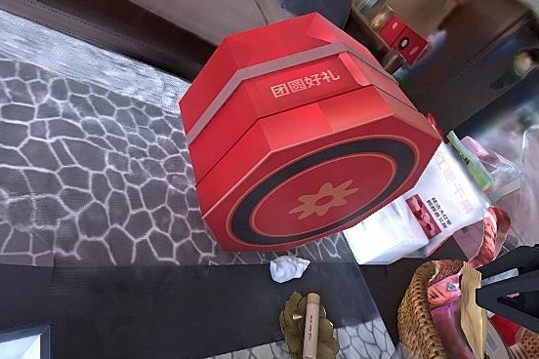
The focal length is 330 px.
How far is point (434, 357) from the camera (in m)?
0.41
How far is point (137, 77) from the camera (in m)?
0.51
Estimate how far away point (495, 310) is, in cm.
28.1
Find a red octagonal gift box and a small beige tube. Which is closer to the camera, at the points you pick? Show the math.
Red octagonal gift box: at (219, 166), depth ≈ 31.0 cm
Small beige tube: at (312, 333), depth ≈ 37.1 cm
Comparison: 31.0 < 37.1
Closer to the camera: red octagonal gift box
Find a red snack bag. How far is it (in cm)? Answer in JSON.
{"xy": [492, 227], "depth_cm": 48.6}
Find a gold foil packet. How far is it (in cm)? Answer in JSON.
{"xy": [471, 280], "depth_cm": 29.7}
